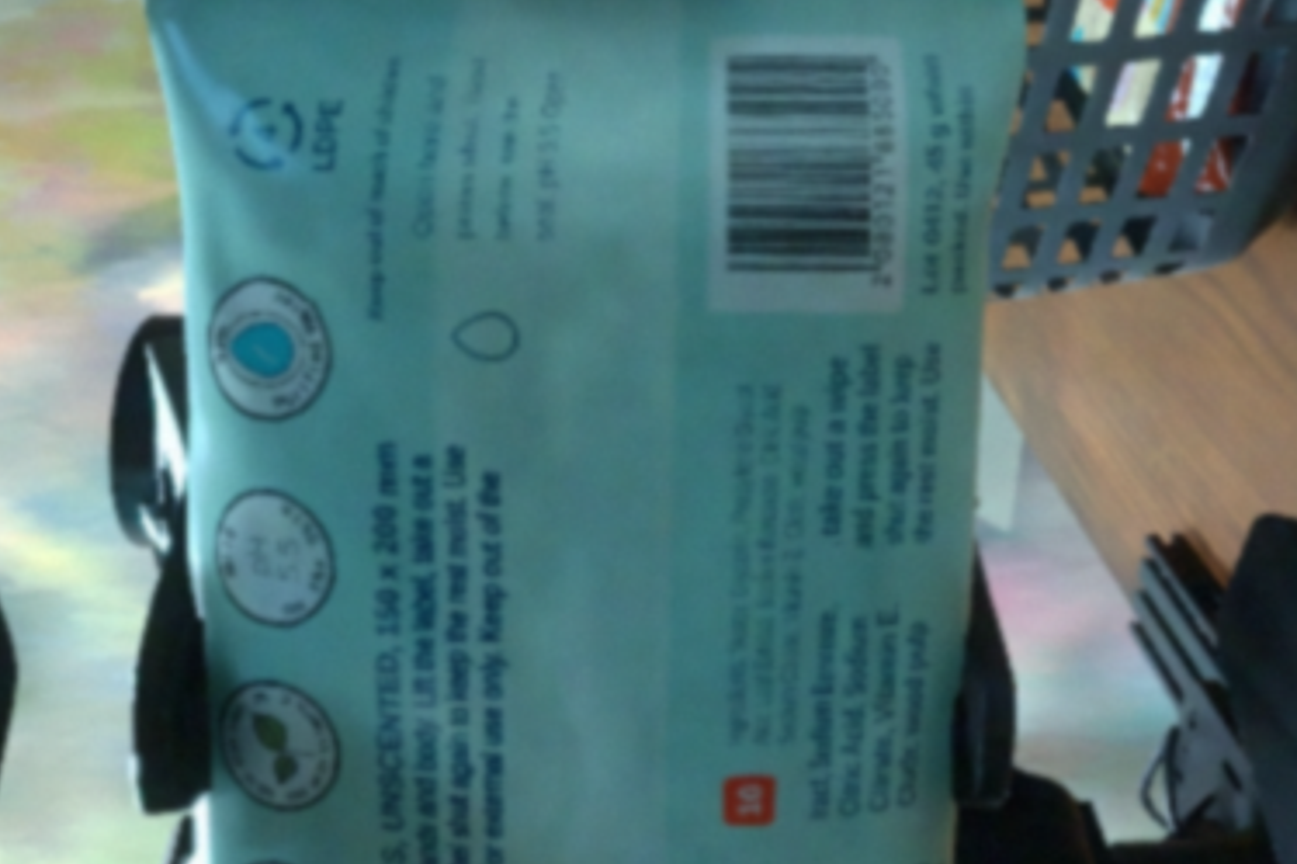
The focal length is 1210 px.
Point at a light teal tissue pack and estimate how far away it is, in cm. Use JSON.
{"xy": [504, 144], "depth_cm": 10.4}
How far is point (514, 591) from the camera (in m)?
0.107
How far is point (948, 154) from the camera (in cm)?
10.6
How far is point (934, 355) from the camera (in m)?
0.106
